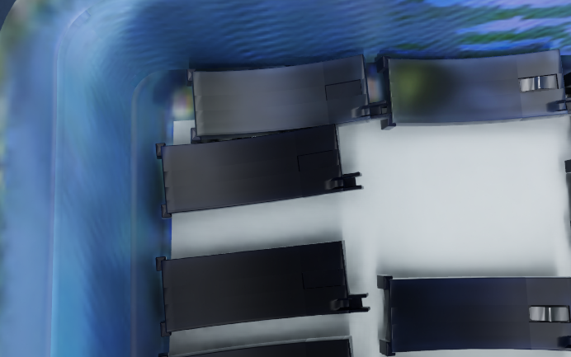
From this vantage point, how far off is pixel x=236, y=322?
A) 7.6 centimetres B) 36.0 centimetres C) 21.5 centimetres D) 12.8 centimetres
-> D
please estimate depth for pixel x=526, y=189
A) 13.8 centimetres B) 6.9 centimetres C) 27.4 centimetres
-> A
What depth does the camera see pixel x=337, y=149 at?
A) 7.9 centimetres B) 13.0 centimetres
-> B
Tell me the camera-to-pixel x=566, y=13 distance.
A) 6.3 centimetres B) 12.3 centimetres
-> B
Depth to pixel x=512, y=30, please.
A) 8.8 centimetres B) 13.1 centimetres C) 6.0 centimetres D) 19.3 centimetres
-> B
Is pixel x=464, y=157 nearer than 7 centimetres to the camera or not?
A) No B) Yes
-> A
